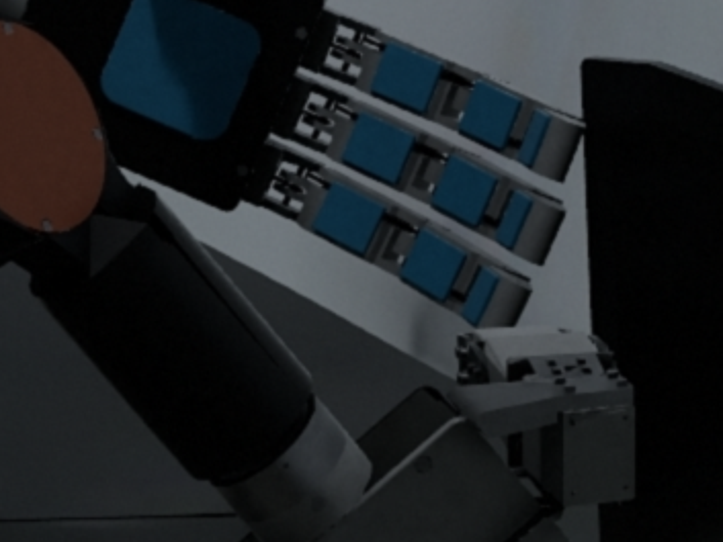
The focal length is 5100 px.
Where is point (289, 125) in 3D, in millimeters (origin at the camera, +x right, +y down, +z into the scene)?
(-30, -61, 2136)

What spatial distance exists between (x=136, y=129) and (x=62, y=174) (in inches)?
26.02

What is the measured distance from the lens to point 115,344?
4.850 feet

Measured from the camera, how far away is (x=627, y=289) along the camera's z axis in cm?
205.6

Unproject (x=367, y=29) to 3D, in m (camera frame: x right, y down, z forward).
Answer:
(0.003, -0.101, 2.140)

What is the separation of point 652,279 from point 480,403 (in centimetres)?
52.7

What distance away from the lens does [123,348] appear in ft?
4.85

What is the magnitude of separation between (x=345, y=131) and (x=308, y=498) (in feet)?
2.10

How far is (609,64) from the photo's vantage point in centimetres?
204.2

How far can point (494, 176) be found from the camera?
2.09 m

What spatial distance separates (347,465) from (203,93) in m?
0.63

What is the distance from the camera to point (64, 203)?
146.7 cm

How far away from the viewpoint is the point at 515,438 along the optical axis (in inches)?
61.55

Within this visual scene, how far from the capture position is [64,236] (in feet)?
4.80

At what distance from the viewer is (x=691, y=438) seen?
2023 mm

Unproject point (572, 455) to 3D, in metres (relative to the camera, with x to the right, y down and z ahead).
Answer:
(0.063, 0.055, 1.519)
